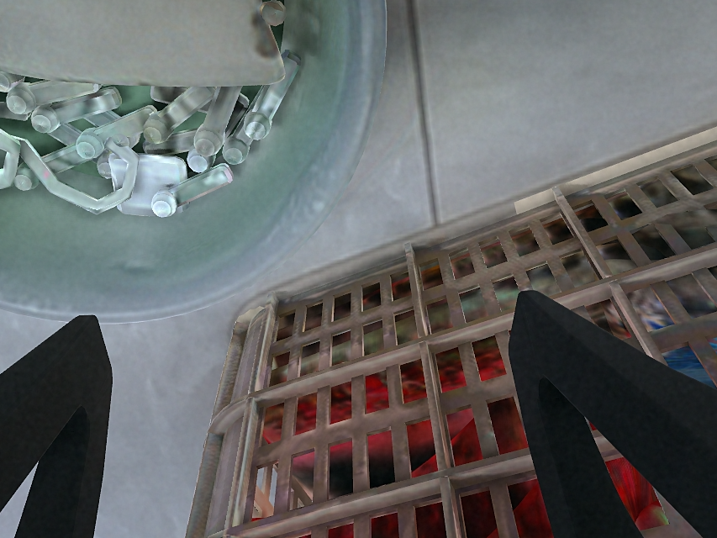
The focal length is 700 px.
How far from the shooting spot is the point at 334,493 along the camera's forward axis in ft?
1.427

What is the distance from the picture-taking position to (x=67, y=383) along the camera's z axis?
3.72 inches

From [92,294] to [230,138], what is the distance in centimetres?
11.1

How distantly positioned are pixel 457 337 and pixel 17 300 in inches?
9.02

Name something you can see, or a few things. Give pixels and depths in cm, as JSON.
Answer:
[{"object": "plastic basket", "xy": [251, 364], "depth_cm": 41.3}]

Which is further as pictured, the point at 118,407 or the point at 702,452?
the point at 118,407

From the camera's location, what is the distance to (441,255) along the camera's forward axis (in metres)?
0.427

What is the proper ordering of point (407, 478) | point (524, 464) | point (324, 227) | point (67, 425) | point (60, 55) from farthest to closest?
point (324, 227)
point (60, 55)
point (407, 478)
point (524, 464)
point (67, 425)

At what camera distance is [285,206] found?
341 mm

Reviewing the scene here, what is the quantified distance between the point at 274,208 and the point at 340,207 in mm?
84

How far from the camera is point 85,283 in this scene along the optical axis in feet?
1.211

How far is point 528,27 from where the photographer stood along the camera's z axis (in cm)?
37.0

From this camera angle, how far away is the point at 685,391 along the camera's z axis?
78mm

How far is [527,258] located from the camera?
38.8 cm

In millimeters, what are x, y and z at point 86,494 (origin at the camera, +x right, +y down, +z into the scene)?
(-40, 33, 101)

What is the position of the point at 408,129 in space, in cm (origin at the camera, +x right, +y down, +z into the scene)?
(2.9, -8.0, 39.9)

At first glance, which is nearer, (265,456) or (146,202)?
(265,456)

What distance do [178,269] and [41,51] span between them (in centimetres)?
12.3
